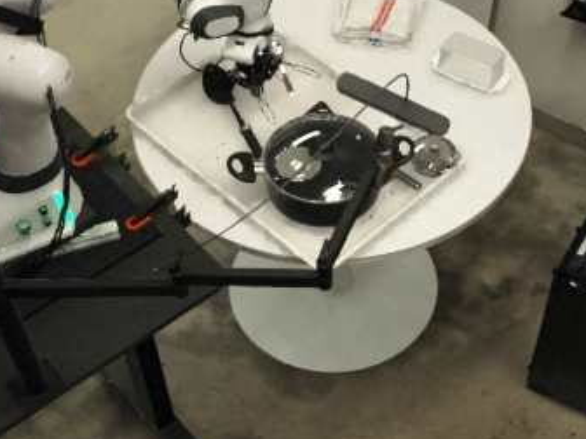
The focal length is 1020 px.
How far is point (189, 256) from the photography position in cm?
185.9

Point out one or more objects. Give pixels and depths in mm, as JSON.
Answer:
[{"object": "butter dish cover", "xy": [483, 68], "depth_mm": 2287}, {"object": "black handled utensil", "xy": [218, 82], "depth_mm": 2367}, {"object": "folded towel", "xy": [379, 20], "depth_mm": 2454}]

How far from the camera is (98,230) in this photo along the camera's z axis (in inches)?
73.47

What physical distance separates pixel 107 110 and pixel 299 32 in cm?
108.3

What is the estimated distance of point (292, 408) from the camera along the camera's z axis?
262.8 cm

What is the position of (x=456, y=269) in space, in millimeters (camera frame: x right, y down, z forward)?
(463, 141, 2895)

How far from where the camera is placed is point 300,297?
2.838 metres

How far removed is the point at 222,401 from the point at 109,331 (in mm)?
941

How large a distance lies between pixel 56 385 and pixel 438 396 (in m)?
1.229

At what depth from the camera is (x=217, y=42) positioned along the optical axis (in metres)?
2.479

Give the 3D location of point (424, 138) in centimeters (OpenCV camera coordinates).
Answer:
(28.3, -17.4, 219.1)

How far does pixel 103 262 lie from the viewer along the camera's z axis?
1.843 metres

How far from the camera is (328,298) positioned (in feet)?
9.284

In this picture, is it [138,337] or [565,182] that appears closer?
[138,337]

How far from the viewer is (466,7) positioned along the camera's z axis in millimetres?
3078

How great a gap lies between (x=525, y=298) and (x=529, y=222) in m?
0.280
